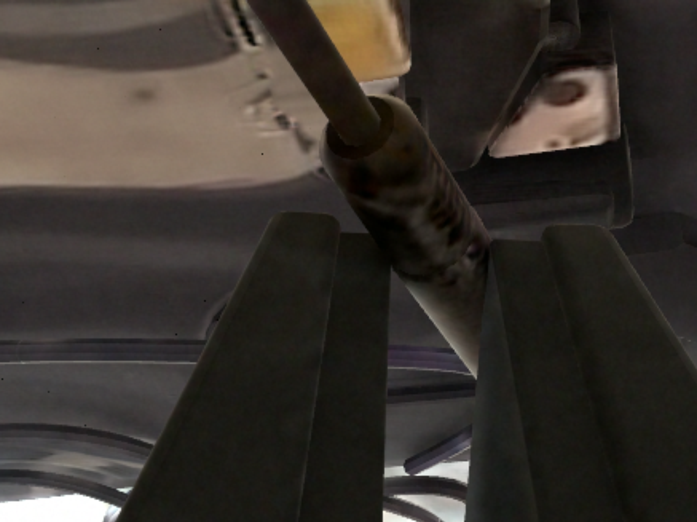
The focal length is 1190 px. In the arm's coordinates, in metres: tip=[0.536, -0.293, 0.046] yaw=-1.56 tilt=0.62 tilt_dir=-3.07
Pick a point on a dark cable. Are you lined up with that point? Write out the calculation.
Dark cable: at (0, 474)
Spot straight below the gripper: above the picture
Offset right in the picture ≈ -0.085 m
Offset up in the picture ≈ -0.183 m
Picture right, in the arm's axes = (cos(yaw), sin(yaw)) = (cos(-1.56), sin(-1.56)) = (0.011, -1.000)
Picture up, in the arm's axes = (-sin(yaw), cos(yaw)) = (1.000, 0.011)
Move = offset right × picture right + offset up × picture up = -0.085 × (0.011, -1.000) + (-0.183) × (1.000, 0.011) = (-0.184, 0.083) m
New position = tip + move = (0.536, -0.293) + (-0.184, 0.083) = (0.352, -0.210) m
Length of the move = √((-0.184)² + 0.083²) = 0.202 m
Lined up (within 0.02 m)? 0.202 ≥ 0.02, so no
